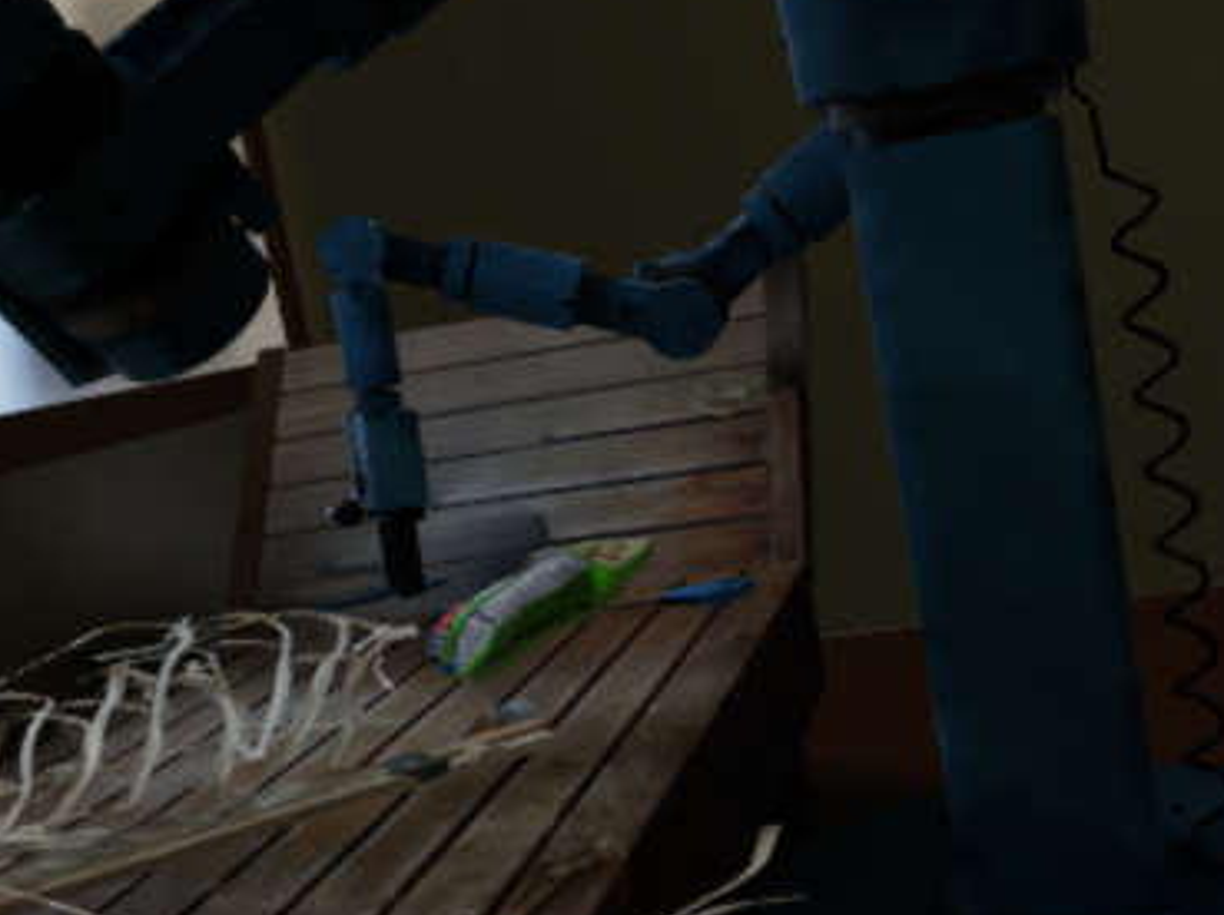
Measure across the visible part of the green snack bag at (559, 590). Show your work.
Real span ≈ 19.5 cm
Edges: (435, 666), (648, 537)
Span in the image = √((648 − 435)² + (666 − 537)²) = 249 px
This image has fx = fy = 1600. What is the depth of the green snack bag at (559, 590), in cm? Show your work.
Depth = focal length × real span / span in the image = 1600 × 19.5 / 249 = 125.3 cm
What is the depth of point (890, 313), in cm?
105.5
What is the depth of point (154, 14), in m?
0.61
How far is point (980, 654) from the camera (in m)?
1.09
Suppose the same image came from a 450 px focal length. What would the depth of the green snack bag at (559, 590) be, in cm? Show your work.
Depth = focal length × real span / span in the image = 450 × 19.5 / 249 = 35.2 cm
